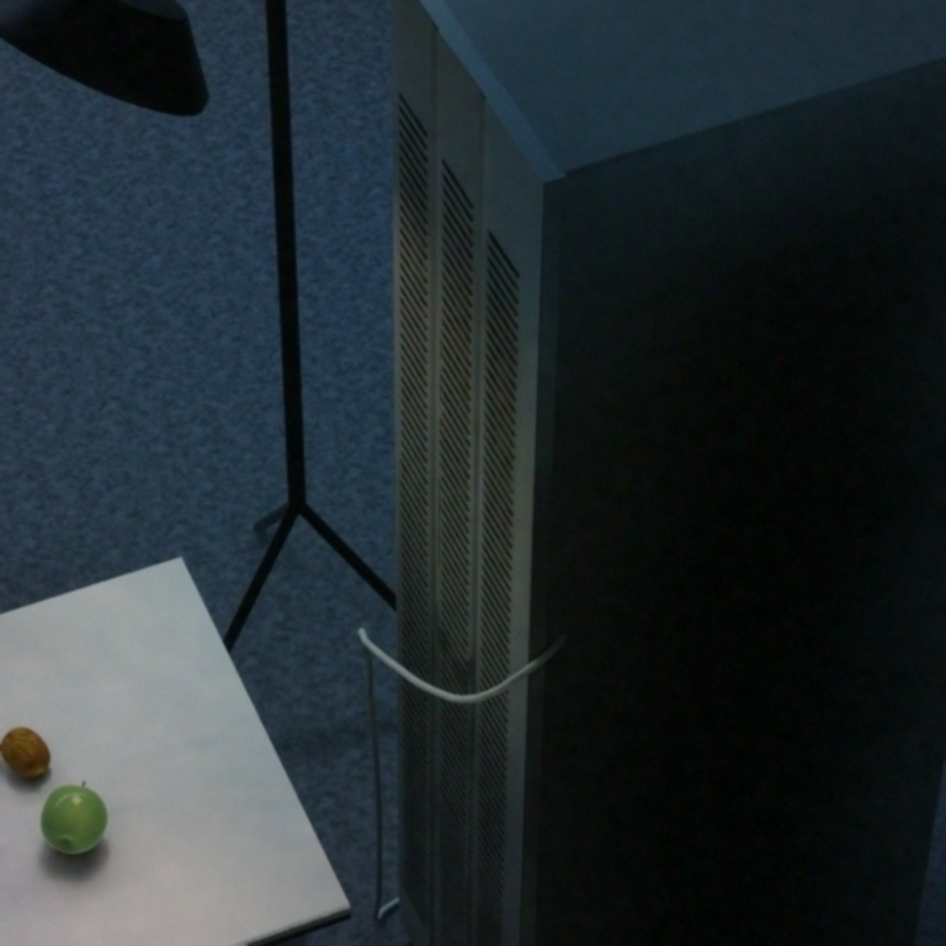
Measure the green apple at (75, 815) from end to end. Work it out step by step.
Real size ≈ 8.0 cm
Endpoints: (48, 843), (97, 794)
Size in pixels = √((97 - 48)² + (843 - 794)²) = 69 px
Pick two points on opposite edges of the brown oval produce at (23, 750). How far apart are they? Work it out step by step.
Real size ≈ 6.6 cm
Endpoints: (6, 733), (44, 771)
Size in pixels = √((44 - 6)² + (771 - 733)²) = 54 px
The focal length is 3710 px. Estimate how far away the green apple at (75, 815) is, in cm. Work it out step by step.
Depth = focal length × real size / size in pixels = 3710 × 8.0 / 69 = 430.1 cm
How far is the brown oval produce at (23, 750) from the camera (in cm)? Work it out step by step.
Depth = focal length × real size / size in pixels = 3710 × 6.6 / 54 = 453.4 cm
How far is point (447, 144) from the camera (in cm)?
389.6
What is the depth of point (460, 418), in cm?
418.4
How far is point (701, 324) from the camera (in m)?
3.91
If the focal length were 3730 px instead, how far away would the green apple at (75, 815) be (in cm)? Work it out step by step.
Depth = focal length × real size / size in pixels = 3730 × 8.0 / 69 = 432.5 cm
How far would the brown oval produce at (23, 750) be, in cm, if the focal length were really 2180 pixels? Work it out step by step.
Depth = focal length × real size / size in pixels = 2180 × 6.6 / 54 = 266.4 cm
